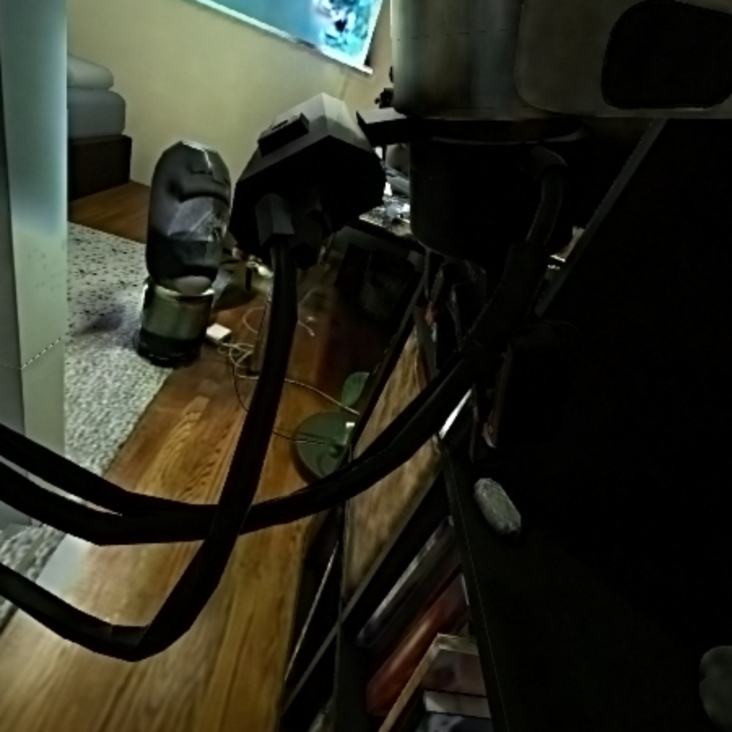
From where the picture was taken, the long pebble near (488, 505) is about 36.2 centimeters away.
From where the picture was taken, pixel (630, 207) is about 26.8 centimeters away.
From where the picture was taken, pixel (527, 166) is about 12.9 centimeters away.
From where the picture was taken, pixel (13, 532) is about 82.4 centimeters away.
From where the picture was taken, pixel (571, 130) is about 13.7 centimeters away.
